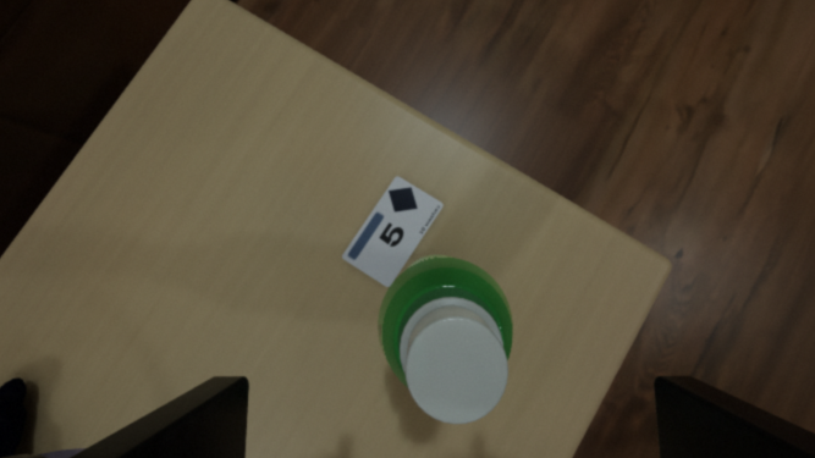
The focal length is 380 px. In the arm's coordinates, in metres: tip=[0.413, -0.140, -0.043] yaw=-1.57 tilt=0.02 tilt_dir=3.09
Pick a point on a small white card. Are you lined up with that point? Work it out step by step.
Small white card: at (414, 210)
Where the gripper would land: (445, 381)
Gap right in the image ~ -0.016 m
Gap up in the image ~ 0.070 m
Image right, in the arm's axes = (cos(yaw), sin(yaw)) = (cos(-1.57), sin(-1.57)) = (0.001, -1.000)
Image up, in the arm's axes = (-sin(yaw), cos(yaw)) = (1.000, 0.001)
Move = gap right * image right + gap up * image up = -0.016 * (0.001, -1.000) + 0.070 * (1.000, 0.001) = (0.070, 0.016) m
New position = tip + move = (0.413, -0.140) + (0.070, 0.016) = (0.483, -0.124) m
Distance to move = sqrt(0.070**2 + 0.016**2) = 0.072 m
Lined up (within 0.02 m)? 0.072 >= 0.02, so no
